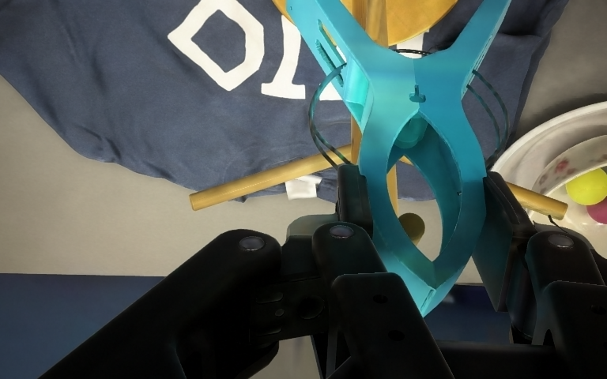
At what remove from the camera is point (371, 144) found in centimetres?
16.6

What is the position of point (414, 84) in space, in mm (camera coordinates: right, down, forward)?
(32, -30, 178)

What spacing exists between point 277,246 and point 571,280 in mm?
55

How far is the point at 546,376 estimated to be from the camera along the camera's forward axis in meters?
0.09

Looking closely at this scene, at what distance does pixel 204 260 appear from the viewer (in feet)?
0.38

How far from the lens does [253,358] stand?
12.5cm

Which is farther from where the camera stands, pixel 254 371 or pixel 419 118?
pixel 419 118

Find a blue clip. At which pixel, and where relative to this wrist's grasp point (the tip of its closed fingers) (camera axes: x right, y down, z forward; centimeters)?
[369, 87], offset (-1.2, -3.3, 0.5)

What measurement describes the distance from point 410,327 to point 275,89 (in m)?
0.50

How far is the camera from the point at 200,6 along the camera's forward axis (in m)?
0.51

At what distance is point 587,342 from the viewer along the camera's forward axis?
0.09m

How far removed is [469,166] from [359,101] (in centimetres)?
5.0

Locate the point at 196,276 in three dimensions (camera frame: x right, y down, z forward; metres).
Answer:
(-0.019, 0.016, 0.111)

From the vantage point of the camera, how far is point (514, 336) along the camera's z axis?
0.14 m

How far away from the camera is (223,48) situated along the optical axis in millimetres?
548

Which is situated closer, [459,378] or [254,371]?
[459,378]

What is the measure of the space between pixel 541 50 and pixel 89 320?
0.88 meters

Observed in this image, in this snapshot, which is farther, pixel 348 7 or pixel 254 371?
pixel 348 7
